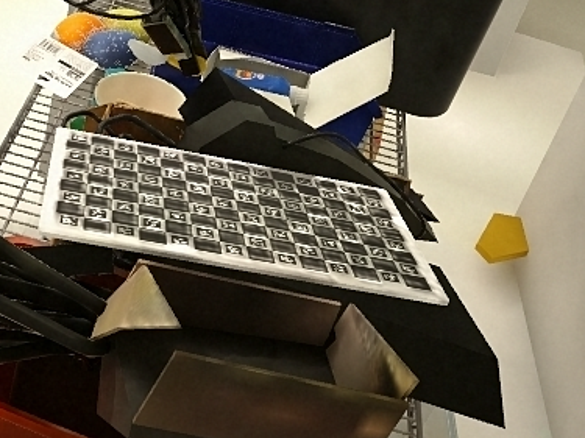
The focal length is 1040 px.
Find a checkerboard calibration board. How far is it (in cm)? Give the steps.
Location: (223, 228)
Endpoints: (46, 180), (419, 248)
Apparent size = √((419 − 46)² + (248 − 180)²) = 379 px
Physical size ≈ 29.5 cm
Distance from the camera = focal length × physical size / apparent size = 1040 × 29.5 / 379 = 80.9 cm
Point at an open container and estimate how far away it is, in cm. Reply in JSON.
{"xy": [202, 401], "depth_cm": 61.9}
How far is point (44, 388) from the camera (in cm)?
79.4
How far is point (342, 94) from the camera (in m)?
1.257
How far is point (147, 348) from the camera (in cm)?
69.2
